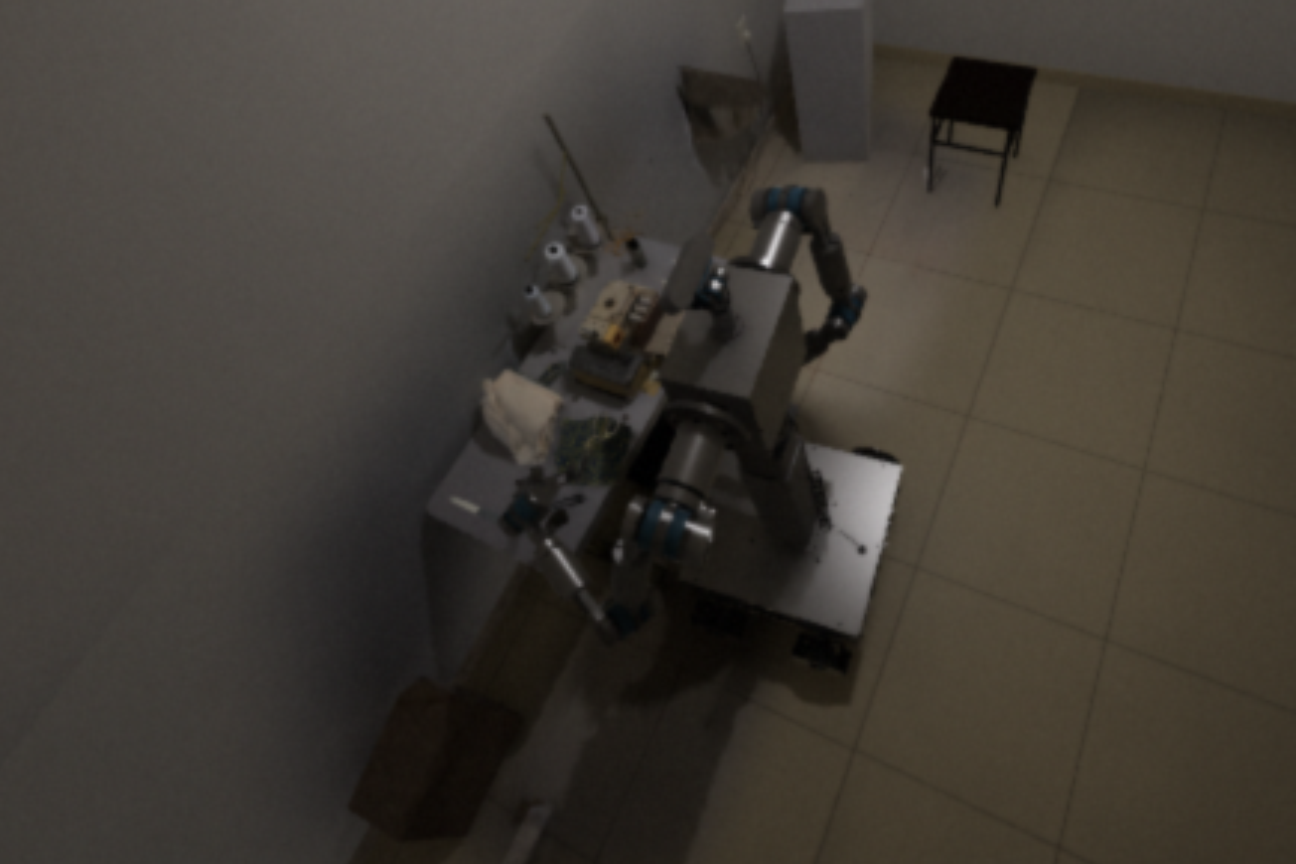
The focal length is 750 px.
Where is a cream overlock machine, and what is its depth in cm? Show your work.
Position in the image: (606, 335)
Opposite edges: (601, 393), (634, 284)
Apparent size = √((634 - 601)² + (393 - 284)²) = 114 px
Actual size ≈ 34.7 cm
Depth = focal length · actual size / apparent size = 750 · 34.7 / 114 = 228.3 cm
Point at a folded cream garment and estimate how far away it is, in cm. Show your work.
Position in the image: (534, 412)
Opposite edges: (480, 401), (554, 433)
Apparent size = √((554 - 480)² + (433 - 401)²) = 81 px
Actual size ≈ 23.0 cm
Depth = focal length · actual size / apparent size = 750 · 23.0 / 81 = 213.0 cm
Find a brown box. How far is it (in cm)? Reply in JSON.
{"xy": [436, 773], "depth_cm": 214.8}
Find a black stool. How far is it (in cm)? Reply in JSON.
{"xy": [990, 93], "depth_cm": 296.7}
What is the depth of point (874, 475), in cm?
242.5
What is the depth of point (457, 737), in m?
2.195
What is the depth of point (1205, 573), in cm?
241.6
